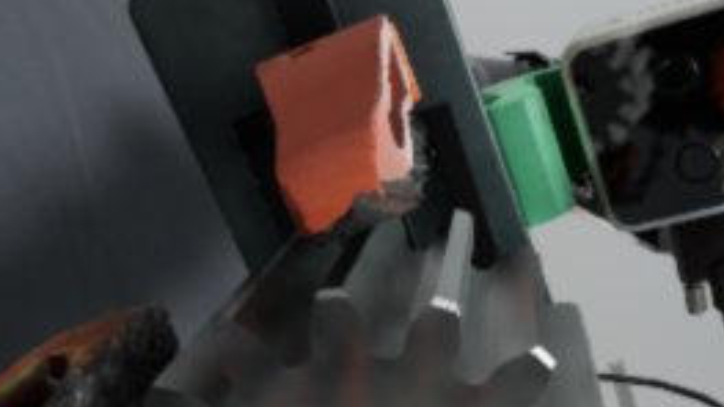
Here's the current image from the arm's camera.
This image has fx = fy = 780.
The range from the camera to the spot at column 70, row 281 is 279 mm.
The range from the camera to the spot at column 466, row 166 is 141 mm.
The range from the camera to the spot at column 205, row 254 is 371 mm.
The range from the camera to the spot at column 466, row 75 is 141 mm.
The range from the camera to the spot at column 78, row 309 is 278 mm.
